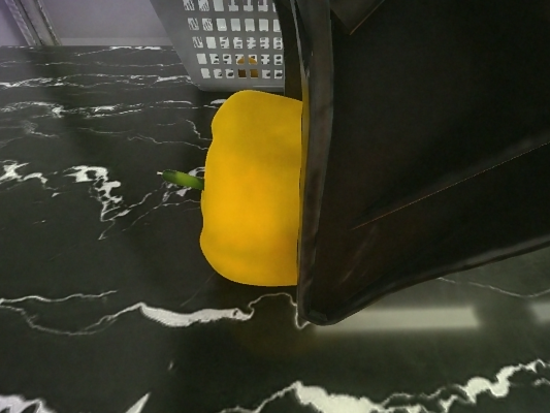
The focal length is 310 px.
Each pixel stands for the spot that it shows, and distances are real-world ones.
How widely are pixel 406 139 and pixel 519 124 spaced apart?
0.063ft

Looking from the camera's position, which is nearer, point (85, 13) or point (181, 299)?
point (181, 299)

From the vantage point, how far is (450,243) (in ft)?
0.242

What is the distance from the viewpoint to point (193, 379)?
4.55 inches

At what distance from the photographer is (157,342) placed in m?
0.126

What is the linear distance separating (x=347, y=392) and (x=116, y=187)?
170 millimetres

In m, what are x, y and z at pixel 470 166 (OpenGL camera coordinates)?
(0.036, 0.007, -0.055)

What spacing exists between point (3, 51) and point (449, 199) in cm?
49.6

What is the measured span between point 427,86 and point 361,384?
10.5 centimetres

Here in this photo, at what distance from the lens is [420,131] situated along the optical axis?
6.3 centimetres

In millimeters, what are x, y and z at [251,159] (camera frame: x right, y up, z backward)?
(-7, 14, -91)

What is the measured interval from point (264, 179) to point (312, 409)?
83 mm

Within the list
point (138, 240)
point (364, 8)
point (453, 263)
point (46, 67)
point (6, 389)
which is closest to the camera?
point (364, 8)

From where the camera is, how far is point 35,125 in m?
0.248

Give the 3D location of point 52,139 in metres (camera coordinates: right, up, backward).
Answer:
(-0.164, 0.049, -0.233)

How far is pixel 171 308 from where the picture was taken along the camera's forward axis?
0.136 metres

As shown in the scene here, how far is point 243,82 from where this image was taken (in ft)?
0.904

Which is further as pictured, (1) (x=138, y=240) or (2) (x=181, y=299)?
(1) (x=138, y=240)

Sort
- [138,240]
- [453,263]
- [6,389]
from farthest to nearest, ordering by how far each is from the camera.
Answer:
1. [138,240]
2. [6,389]
3. [453,263]

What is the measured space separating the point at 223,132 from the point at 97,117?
0.209 metres

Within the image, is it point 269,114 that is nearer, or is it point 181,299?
point 269,114

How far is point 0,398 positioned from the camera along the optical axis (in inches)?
4.46

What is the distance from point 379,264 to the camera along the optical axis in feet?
0.272
